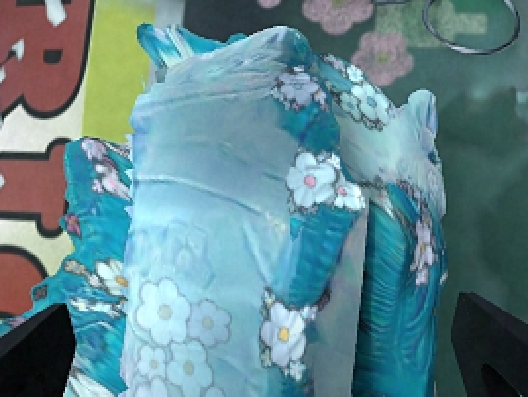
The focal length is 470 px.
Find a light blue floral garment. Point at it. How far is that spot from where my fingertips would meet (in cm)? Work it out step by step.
Where the fingertips would meet: pixel (260, 318), depth: about 10.9 cm
Light blue floral garment: pixel (222, 386), depth: about 17.3 cm
Ahead = object depth - fingertip depth = 17.3 - 10.9 = 6.4 cm
Right of the fingertips: about -1.3 cm
Down from the fingertips: about 4.9 cm
Total distance = sqrt(ahead^2 + right^2 + down^2) = sqrt(6.4^2 + (-1.3)^2 + 4.9^2) = 8.2 cm
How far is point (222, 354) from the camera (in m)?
0.174
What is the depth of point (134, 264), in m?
0.186
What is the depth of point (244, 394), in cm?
17.0
